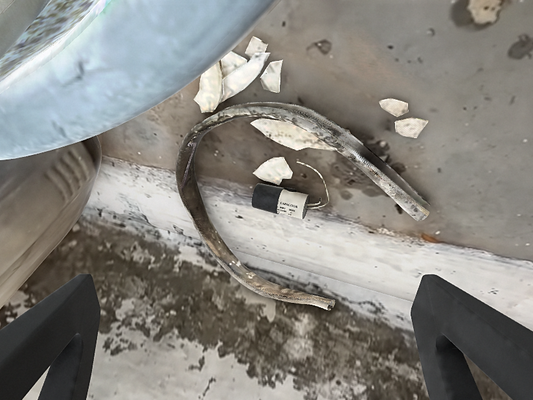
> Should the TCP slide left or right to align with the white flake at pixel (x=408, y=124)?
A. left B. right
B
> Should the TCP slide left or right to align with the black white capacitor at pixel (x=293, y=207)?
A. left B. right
B
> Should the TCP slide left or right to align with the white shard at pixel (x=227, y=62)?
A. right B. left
B
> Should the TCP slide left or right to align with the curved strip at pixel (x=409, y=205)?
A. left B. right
B
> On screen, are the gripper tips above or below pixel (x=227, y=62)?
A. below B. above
A
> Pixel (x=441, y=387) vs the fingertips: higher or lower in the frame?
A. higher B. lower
B
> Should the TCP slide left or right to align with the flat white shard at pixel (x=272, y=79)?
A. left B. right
B
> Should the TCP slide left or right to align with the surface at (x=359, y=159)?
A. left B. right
B
